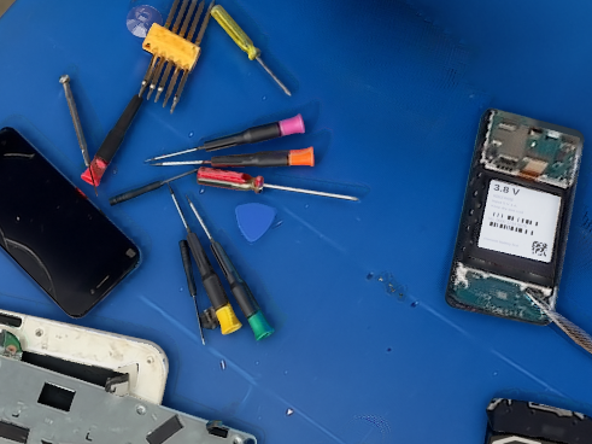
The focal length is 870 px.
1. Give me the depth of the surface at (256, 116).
681 mm.
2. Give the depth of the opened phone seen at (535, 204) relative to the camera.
668 mm.
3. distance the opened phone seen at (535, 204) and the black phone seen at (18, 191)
389 mm.
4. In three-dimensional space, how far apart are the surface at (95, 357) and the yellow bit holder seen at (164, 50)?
242 mm.
